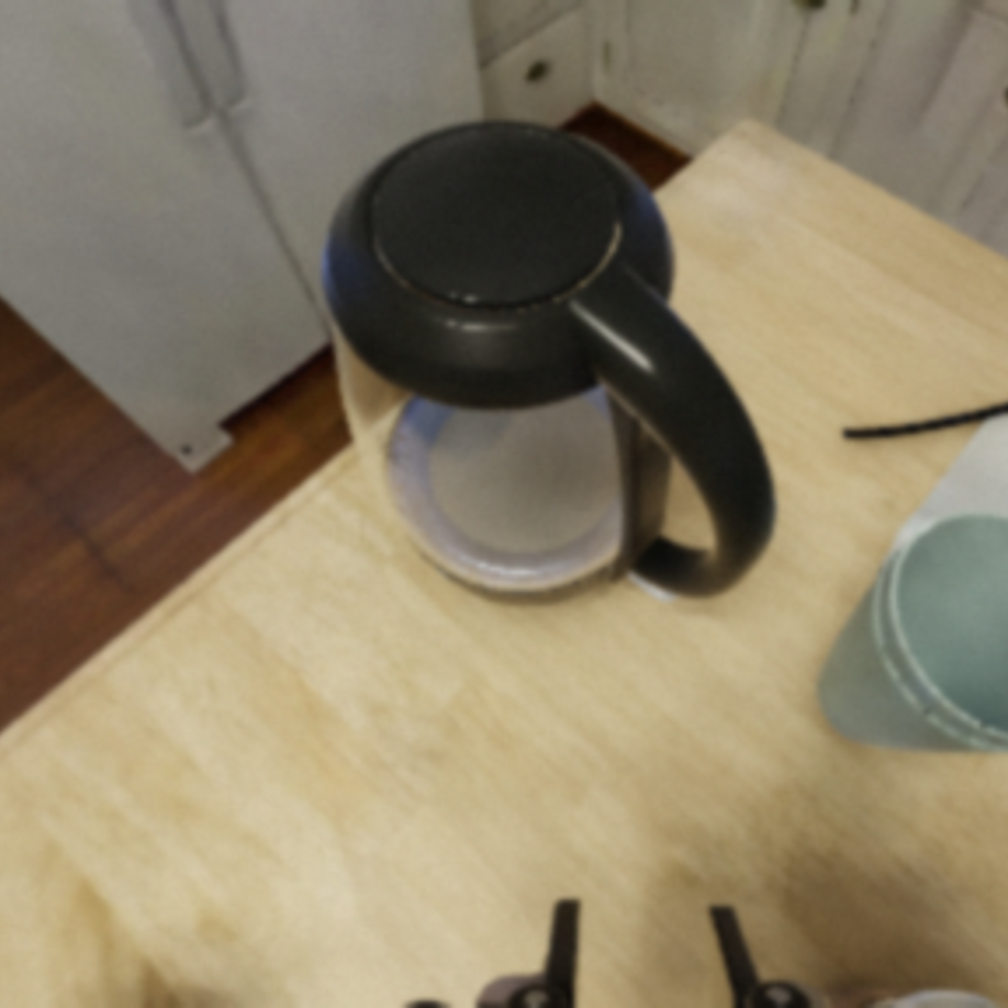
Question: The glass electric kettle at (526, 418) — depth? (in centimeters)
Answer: approximately 23.4cm

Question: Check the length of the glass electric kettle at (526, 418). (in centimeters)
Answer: approximately 22.1cm

